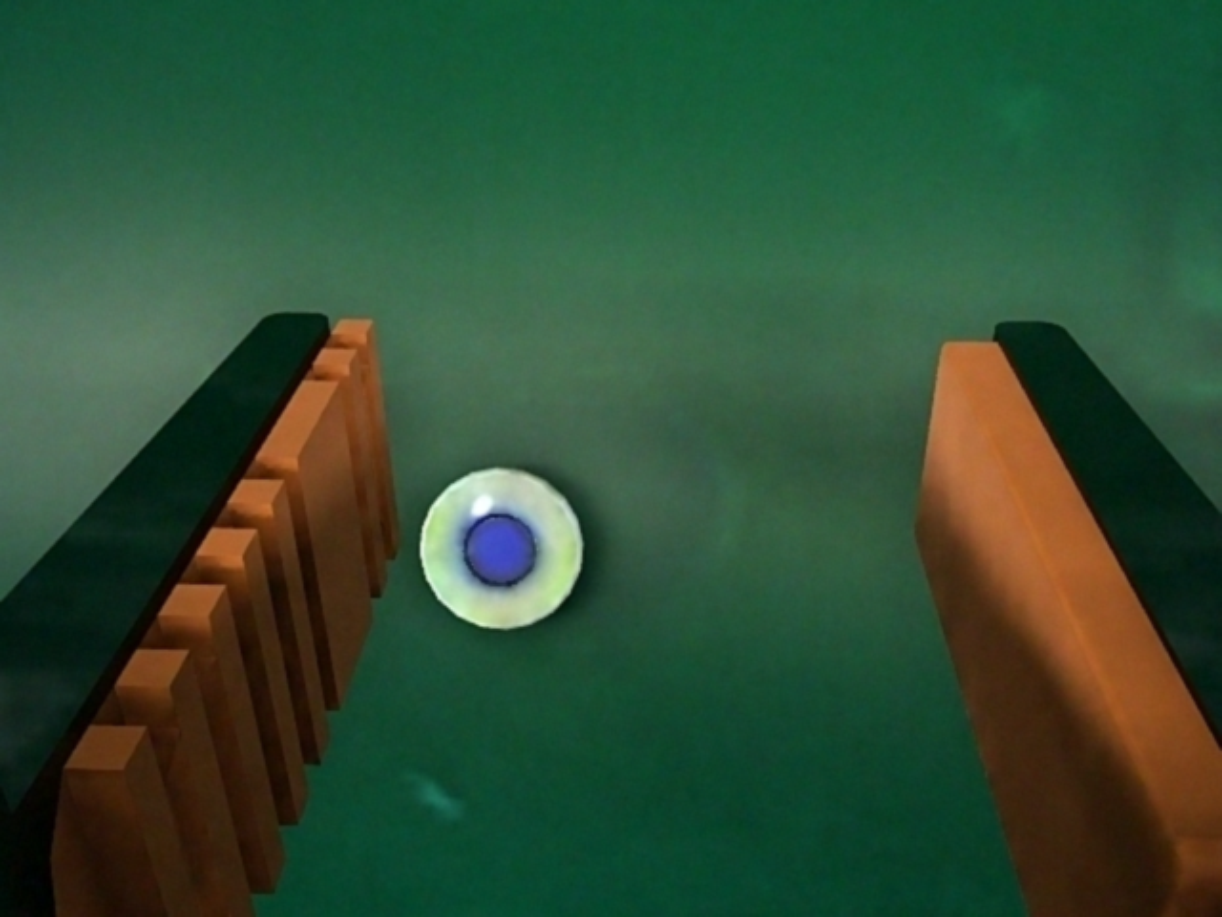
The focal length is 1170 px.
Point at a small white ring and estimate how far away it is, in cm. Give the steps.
Location: (503, 579)
Opposite edges: (420, 547), (582, 547)
Size in the image = 582 − 420 = 162 px
Actual size ≈ 1.5 cm
Distance from the camera = focal length × actual size ÷ size in the image = 1170 × 1.5 ÷ 162 = 10.8 cm
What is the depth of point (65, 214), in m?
0.106
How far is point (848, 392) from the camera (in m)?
0.104
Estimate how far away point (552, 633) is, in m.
0.108
